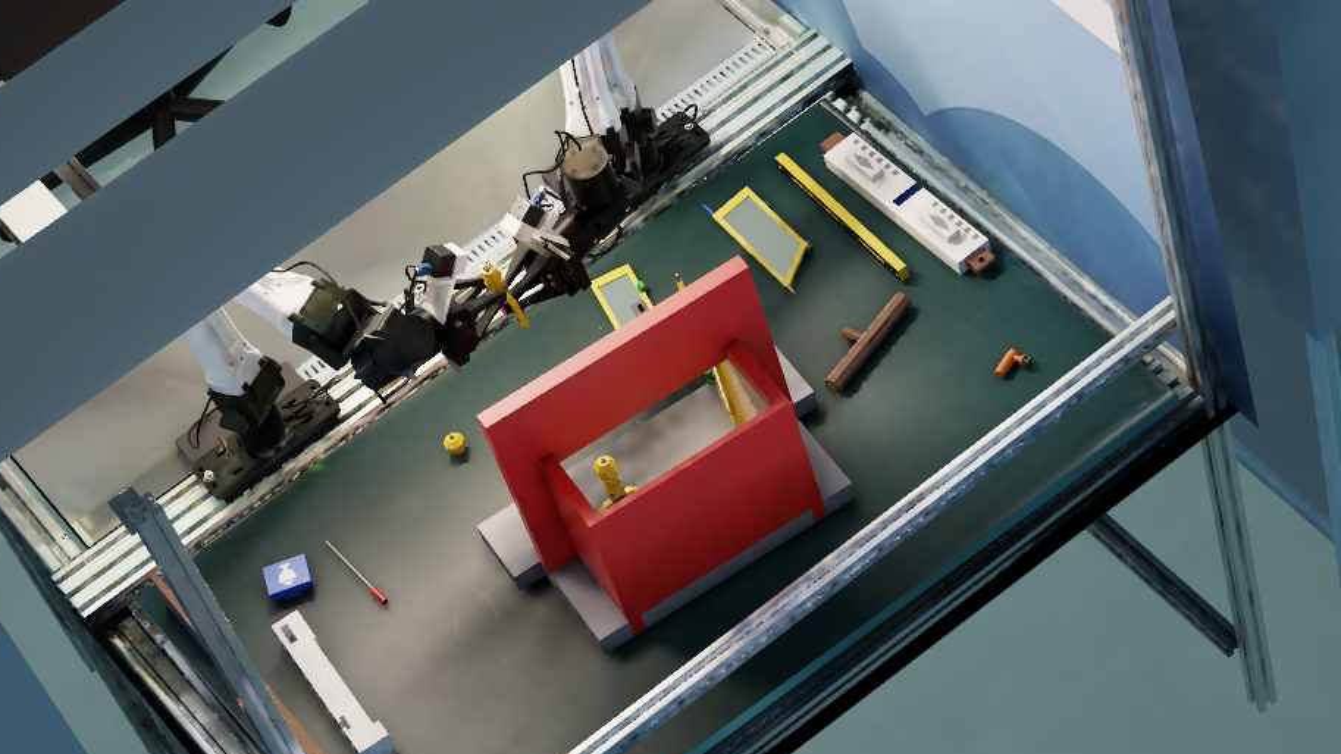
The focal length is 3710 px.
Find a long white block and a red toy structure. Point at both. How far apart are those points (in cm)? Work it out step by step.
Long white block: at (883, 187), depth ≈ 477.3 cm
Red toy structure: at (746, 496), depth ≈ 442.1 cm
Gap in the image plane ≈ 44.6 cm
Depth gap = 477.3 − 442.1 = 35.2 cm
Straight-line distance = √(gap in the image plane² + depth gap²) = √(44.6² + 35.2²) = 56.8 cm
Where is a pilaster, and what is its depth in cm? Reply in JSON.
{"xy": [301, 637], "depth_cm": 456.2}
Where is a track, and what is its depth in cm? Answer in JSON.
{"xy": [861, 230], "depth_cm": 474.4}
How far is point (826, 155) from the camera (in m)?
4.828
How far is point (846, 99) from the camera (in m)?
4.976
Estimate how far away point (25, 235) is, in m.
5.088
